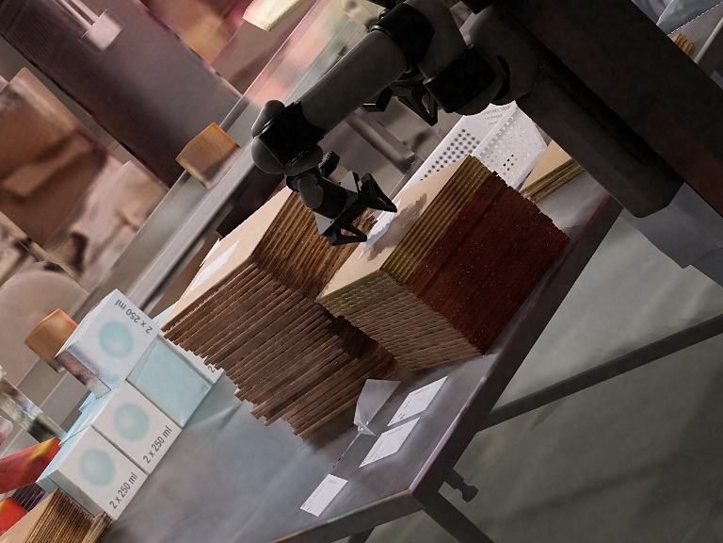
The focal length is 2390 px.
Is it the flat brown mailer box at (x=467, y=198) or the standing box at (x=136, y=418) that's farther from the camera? the standing box
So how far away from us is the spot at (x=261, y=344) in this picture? ~4.23 m
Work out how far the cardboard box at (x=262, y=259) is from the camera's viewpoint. ~4.10 m
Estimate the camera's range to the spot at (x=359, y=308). ~4.01 m
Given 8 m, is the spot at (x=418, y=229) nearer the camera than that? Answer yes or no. yes
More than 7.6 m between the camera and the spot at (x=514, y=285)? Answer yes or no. no
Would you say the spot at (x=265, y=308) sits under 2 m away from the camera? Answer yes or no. no
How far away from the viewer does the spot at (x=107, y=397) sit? ~5.29 m
